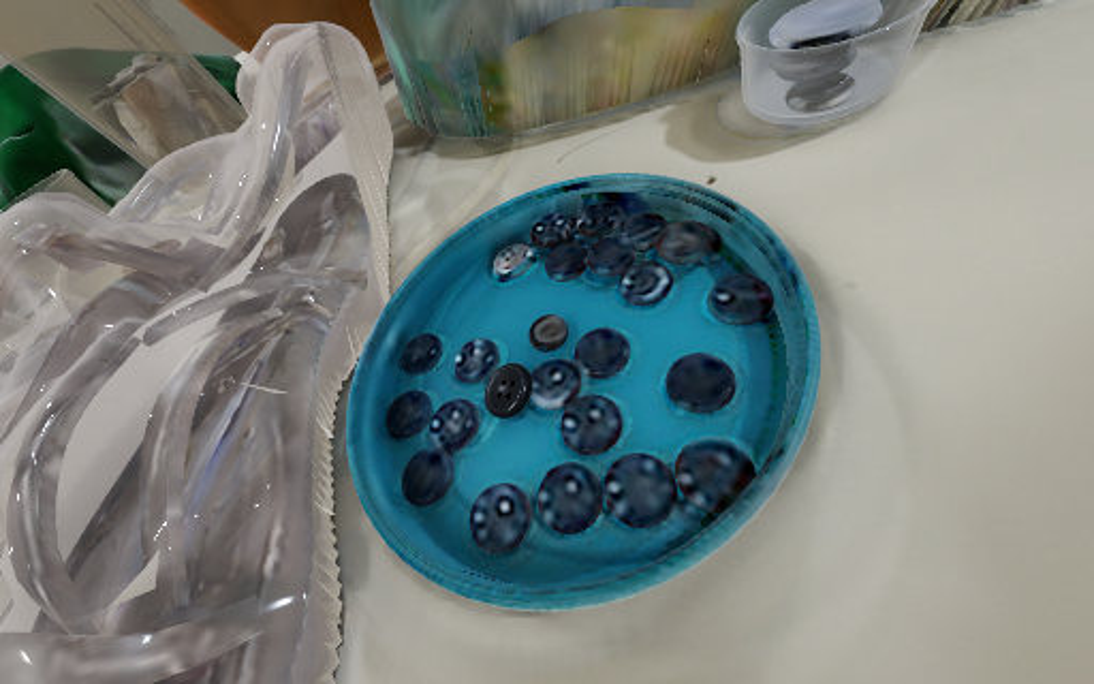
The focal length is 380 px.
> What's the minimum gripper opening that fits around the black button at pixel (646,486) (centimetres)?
1.3 cm
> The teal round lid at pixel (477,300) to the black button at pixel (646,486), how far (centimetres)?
7.2 cm
